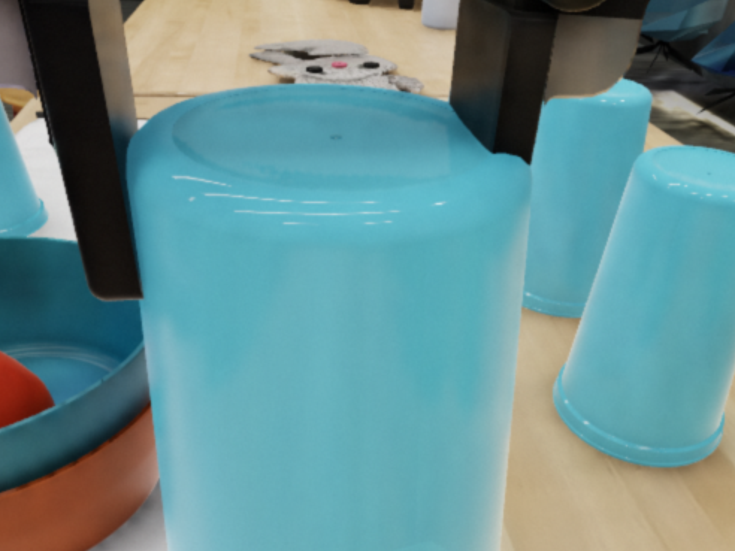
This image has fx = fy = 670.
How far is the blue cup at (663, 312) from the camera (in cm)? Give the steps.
Actual span ≈ 12.8 cm
Opposite edges: (624, 461), (708, 147)
Apparent span = √((708 − 624)² + (461 − 147)²) = 325 px
Depth = focal length × actual span / apparent span = 670 × 12.8 / 325 = 26.4 cm
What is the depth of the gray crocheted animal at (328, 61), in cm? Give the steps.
Actual span ≈ 18.0 cm
Opposite edges: (249, 55), (397, 68)
Apparent span = √((397 − 249)² + (68 − 55)²) = 149 px
Depth = focal length × actual span / apparent span = 670 × 18.0 / 149 = 80.9 cm
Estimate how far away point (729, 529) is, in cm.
25.4
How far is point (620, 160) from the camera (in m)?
0.331
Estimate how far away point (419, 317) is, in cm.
8.0
